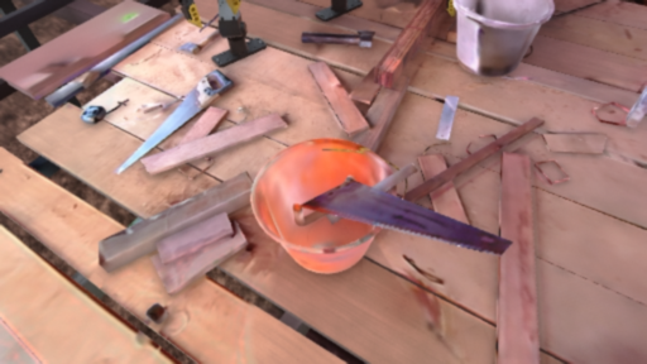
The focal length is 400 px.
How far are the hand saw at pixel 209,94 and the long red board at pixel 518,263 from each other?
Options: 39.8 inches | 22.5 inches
39.8 inches
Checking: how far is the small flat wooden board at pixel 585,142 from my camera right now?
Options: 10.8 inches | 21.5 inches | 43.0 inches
43.0 inches
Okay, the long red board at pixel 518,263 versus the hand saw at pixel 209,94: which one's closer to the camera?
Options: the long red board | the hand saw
the long red board
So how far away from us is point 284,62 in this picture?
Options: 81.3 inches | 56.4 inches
56.4 inches
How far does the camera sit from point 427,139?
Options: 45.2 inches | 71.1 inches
45.2 inches
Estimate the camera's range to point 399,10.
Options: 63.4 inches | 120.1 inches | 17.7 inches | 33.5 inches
63.4 inches
